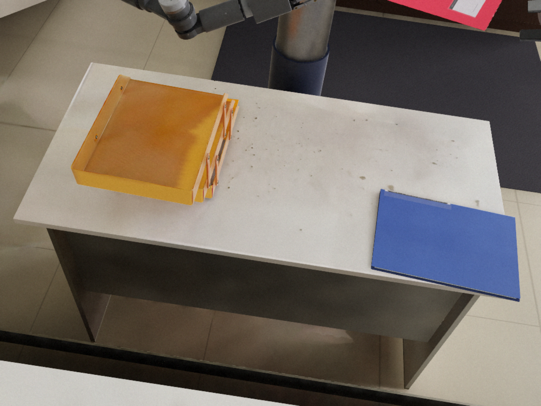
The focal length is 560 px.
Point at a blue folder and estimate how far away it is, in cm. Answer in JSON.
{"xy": [450, 241], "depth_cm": 139.1}
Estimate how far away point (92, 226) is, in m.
1.341
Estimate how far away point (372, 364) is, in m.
1.952
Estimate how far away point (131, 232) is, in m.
1.340
